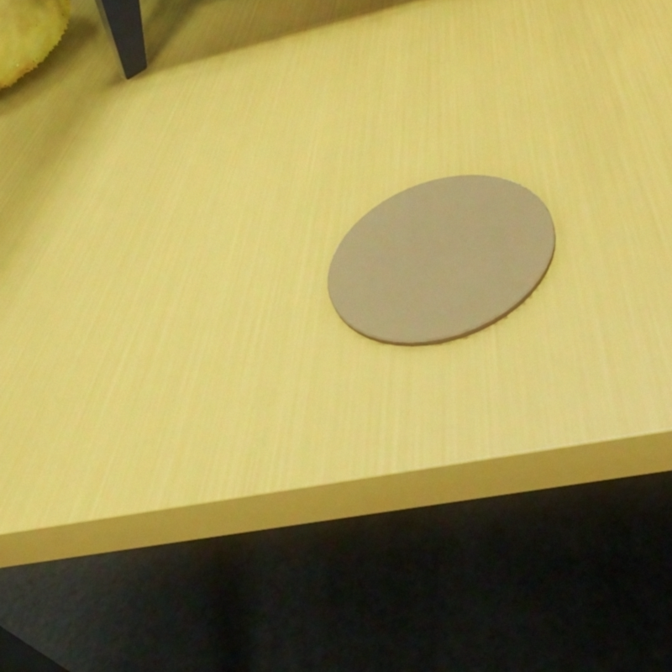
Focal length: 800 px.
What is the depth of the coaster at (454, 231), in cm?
35.6
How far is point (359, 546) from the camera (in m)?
1.099
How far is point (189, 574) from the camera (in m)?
1.144
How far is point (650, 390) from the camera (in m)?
0.280
